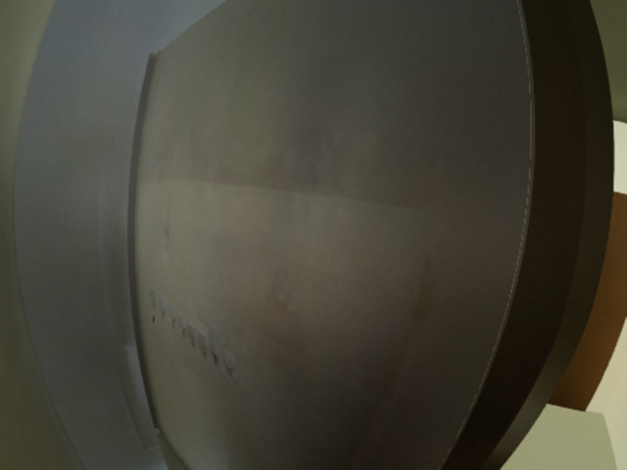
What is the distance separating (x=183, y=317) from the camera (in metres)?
0.478

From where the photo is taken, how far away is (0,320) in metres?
0.227

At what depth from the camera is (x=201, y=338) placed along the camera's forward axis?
43.6 centimetres

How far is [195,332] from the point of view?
1.486ft

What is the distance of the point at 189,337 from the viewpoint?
1.533ft

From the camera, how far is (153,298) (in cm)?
57.0

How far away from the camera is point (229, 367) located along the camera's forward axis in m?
0.395
